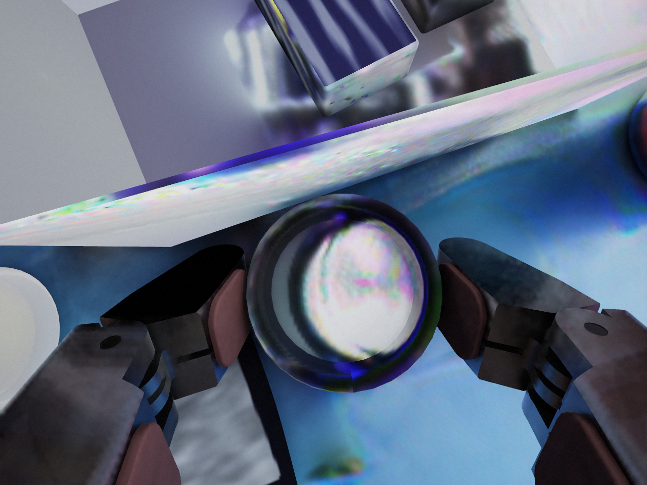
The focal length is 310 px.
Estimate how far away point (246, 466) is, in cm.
14.0
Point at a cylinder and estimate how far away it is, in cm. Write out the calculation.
Position in the image: (370, 305)
Edge pixels: (343, 193), (343, 392)
Apparent size = 392 - 193 = 199 px
Real size ≈ 7.5 cm
Distance from the camera = focal length · real size / apparent size = 310 · 7.5 / 199 = 11.7 cm
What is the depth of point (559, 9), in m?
0.175
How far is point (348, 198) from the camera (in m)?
0.121
